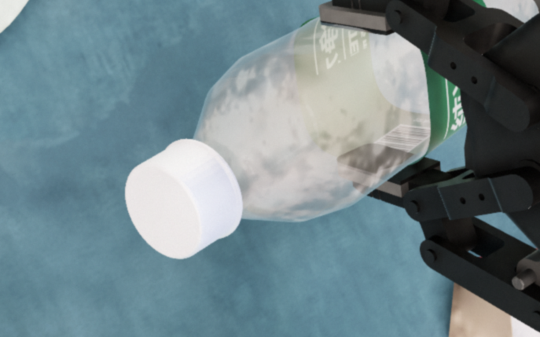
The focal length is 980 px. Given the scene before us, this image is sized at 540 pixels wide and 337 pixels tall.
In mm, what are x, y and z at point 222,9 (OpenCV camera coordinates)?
(-22, -73, 447)

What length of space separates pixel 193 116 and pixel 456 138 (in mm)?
148

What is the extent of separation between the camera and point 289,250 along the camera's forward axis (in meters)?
0.463

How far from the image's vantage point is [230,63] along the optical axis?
0.449 metres

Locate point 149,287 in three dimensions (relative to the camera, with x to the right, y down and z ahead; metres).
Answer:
(-0.052, 0.052, 0.432)

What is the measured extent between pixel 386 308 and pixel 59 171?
0.177 m

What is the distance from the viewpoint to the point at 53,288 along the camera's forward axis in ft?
1.353

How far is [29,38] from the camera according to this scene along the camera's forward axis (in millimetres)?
407

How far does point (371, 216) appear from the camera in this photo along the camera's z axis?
1.587ft

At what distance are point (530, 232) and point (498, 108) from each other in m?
0.046

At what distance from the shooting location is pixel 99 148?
421 mm

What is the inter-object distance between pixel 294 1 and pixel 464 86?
171 millimetres

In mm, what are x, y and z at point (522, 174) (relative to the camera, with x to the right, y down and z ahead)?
(78, 2, 302)

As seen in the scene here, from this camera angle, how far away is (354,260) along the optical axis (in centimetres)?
47.9

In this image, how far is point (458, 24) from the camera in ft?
1.044

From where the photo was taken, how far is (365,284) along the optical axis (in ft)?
1.582
